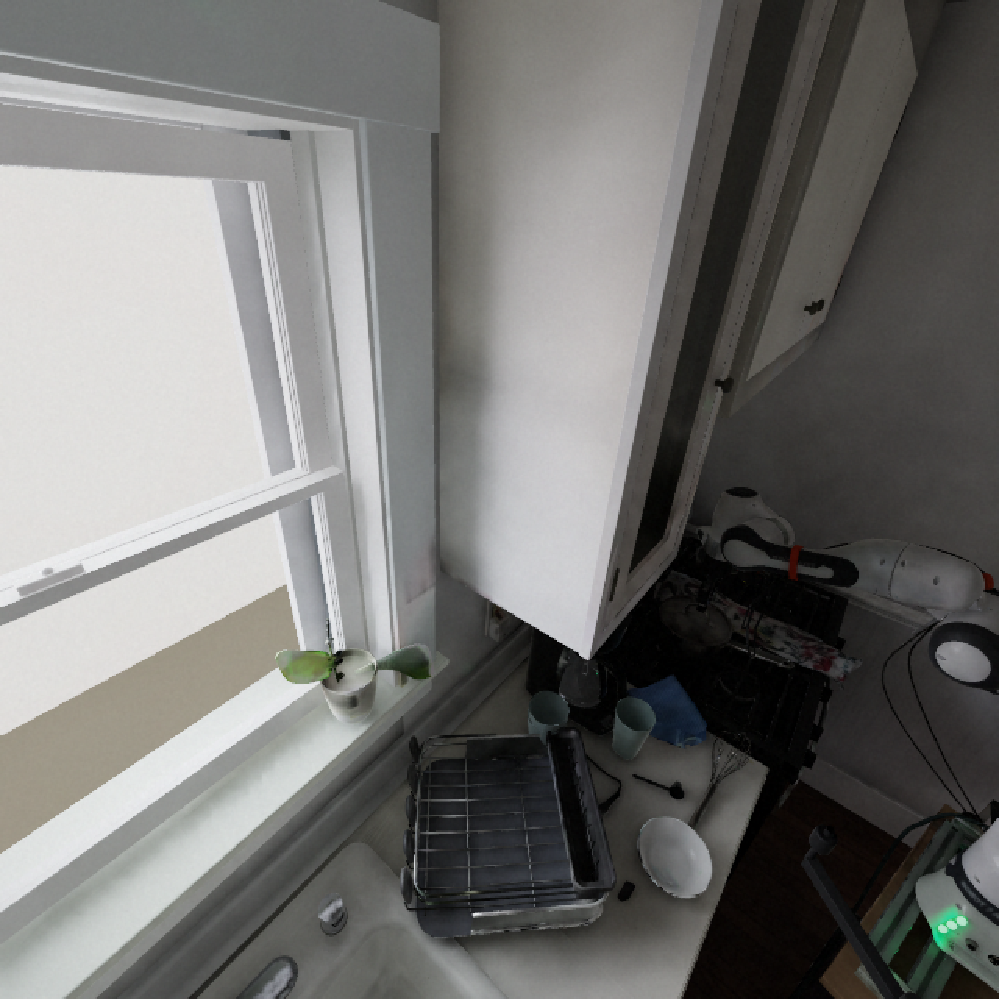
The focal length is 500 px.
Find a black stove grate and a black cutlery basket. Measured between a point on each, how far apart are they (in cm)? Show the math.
Black stove grate: at (837, 617), depth ~ 156.7 cm
Black cutlery basket: at (568, 799), depth ~ 102.3 cm
Difference across the image ~ 94.4 cm
Depth difference = 156.7 - 102.3 = 54.4 cm
Straight-line distance = sqrt(difference across the image**2 + depth difference**2) = sqrt(94.4**2 + 54.4**2) = 109.0 cm
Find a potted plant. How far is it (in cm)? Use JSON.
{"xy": [350, 675], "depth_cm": 88.6}
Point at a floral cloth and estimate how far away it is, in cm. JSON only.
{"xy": [814, 653], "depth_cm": 139.8}
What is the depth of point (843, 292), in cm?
145.0
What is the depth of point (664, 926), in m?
0.897
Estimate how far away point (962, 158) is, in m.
1.214
